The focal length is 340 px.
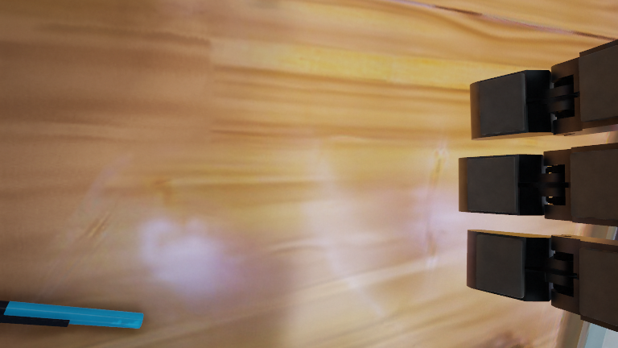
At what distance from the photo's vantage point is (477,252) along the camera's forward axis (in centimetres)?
16.9

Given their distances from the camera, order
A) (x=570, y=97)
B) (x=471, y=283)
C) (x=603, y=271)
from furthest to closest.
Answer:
(x=471, y=283) > (x=570, y=97) > (x=603, y=271)

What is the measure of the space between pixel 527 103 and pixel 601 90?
0.111 feet

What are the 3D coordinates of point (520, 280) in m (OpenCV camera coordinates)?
(0.095, 0.048, 0.154)

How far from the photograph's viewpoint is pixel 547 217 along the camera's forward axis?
0.16 metres

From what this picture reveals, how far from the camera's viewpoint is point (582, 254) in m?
0.14

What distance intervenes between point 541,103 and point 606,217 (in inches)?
2.28

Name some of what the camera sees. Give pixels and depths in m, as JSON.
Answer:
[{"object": "teal cylinder", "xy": [94, 316], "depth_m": 0.210}]

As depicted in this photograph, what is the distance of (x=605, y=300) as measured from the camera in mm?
127

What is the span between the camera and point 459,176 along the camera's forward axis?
18.3 centimetres

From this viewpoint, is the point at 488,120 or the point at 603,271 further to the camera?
the point at 488,120

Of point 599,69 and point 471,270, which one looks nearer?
point 599,69

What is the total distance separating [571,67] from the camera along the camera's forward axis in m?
0.15

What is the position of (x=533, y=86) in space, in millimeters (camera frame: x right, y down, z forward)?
(102, -40, 156)

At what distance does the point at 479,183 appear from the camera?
0.17m

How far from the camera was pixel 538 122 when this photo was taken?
0.16 m

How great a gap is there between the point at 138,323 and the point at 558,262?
0.24 m
